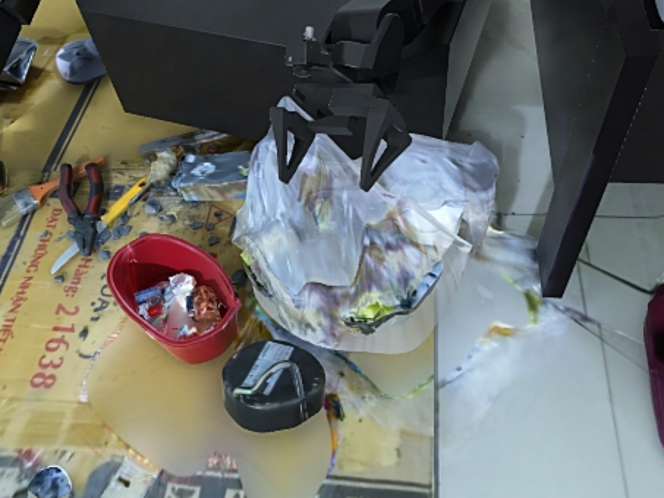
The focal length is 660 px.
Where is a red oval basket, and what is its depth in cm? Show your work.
Position in the image: (164, 248)
Edge pixels: (124, 245), (232, 342)
Apparent size = √((232 − 124)² + (342 − 245)²) = 145 px
Physical size ≈ 20.1 cm
Distance from the camera = focal length × physical size ÷ apparent size = 660 × 20.1 ÷ 145 = 91.5 cm
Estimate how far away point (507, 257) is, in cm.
98.2
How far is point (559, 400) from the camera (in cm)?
84.2
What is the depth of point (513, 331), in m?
0.909
